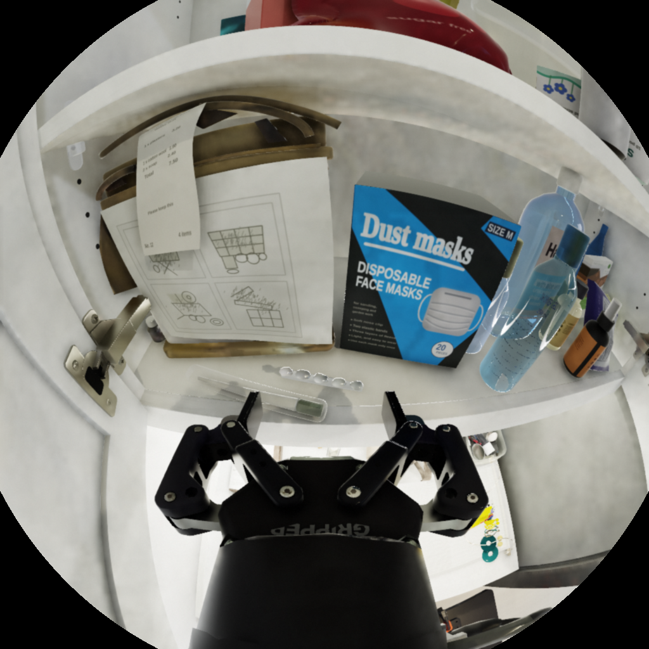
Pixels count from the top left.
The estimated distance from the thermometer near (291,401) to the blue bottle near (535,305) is 8.7 inches.
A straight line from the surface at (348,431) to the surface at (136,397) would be 8.0 inches long.
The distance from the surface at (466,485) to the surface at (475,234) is 6.3 inches.
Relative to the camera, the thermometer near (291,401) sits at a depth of 7.8 inches.
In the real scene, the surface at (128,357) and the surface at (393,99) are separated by 13.5 inches, point to point.
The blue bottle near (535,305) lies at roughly 6.1 inches from the camera.
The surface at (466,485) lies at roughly 3.1 inches from the camera.
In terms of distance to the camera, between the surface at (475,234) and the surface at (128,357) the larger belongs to the surface at (128,357).
